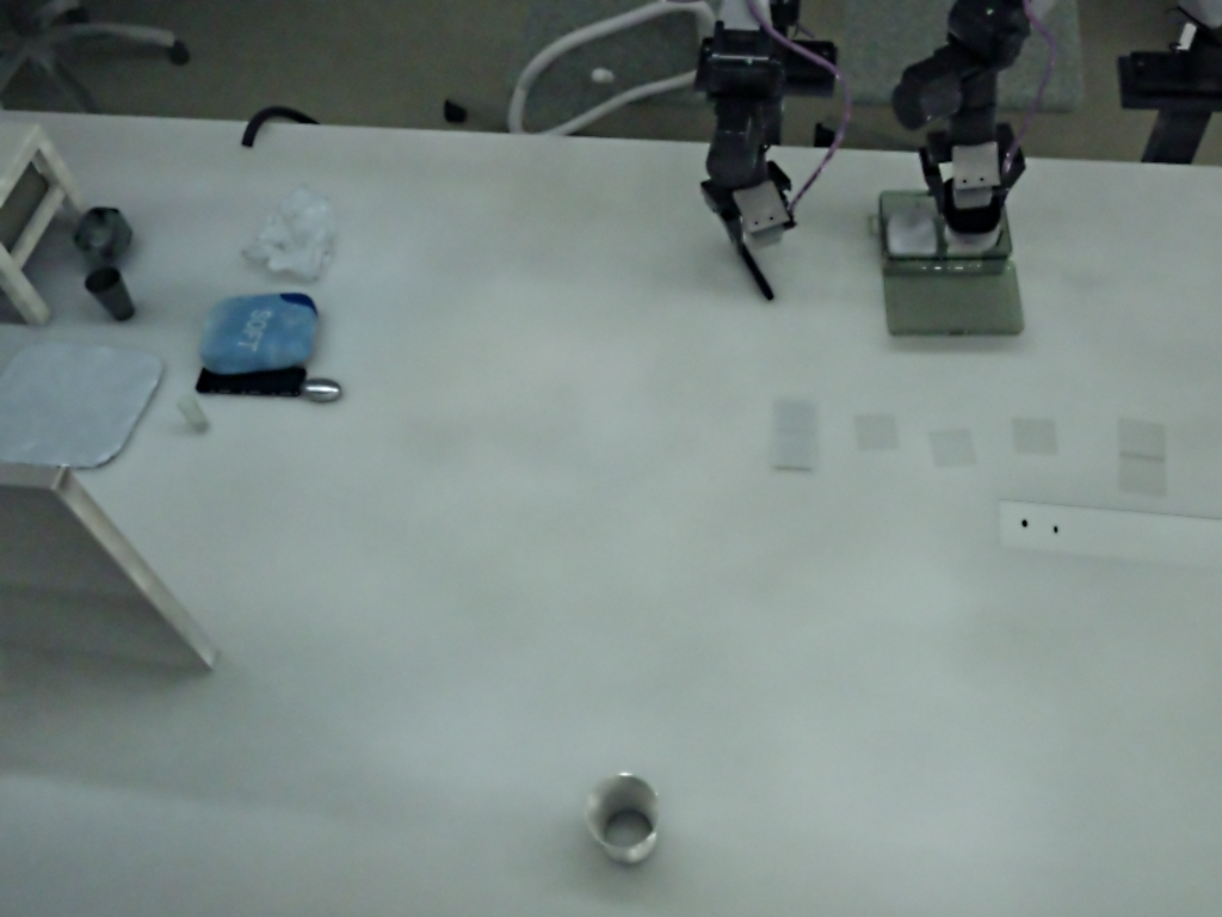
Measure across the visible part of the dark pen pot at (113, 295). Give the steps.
Real span ≈ 7.8 cm
Edges: (93, 269), (133, 314)
Span in the image = √((133 - 93)² + (314 - 269)²) = 60 px
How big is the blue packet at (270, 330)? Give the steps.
Real span ≈ 14.8 cm
Edges: (200, 338), (316, 326)
Span in the image = √((316 - 200)² + (338 - 326)²) = 117 px
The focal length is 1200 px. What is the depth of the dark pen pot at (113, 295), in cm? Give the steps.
Depth = focal length · real span / span in the image = 1200 · 7.8 / 60 = 156.0 cm
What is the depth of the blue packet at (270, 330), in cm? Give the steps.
Depth = focal length · real span / span in the image = 1200 · 14.8 / 117 = 151.8 cm
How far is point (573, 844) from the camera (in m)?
1.207
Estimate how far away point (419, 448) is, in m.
1.496
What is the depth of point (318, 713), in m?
1.309
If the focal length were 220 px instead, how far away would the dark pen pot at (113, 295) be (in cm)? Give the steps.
Depth = focal length · real span / span in the image = 220 · 7.8 / 60 = 28.6 cm
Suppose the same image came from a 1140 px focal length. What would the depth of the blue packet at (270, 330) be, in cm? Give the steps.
Depth = focal length · real span / span in the image = 1140 · 14.8 / 117 = 144.2 cm
